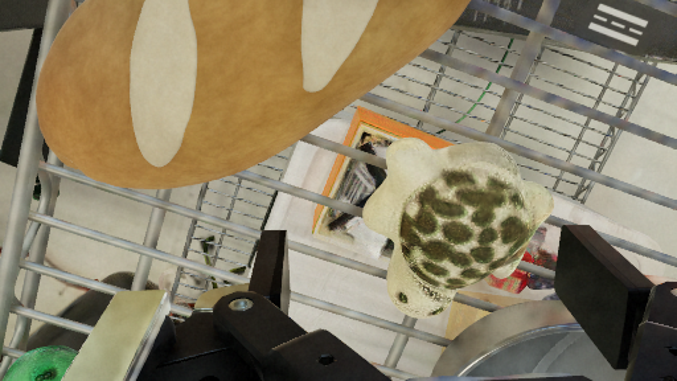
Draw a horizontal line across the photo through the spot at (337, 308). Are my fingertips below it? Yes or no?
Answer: no
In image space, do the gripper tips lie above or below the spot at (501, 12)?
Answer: below
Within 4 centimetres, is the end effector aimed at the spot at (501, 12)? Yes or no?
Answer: no
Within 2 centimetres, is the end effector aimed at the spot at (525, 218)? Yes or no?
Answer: no
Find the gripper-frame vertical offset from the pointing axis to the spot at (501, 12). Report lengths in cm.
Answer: up 6 centimetres
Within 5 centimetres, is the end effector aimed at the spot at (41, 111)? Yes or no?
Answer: no
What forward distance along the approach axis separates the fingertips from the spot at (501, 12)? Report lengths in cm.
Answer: 4 centimetres
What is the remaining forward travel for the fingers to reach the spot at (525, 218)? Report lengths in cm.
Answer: 1 centimetre
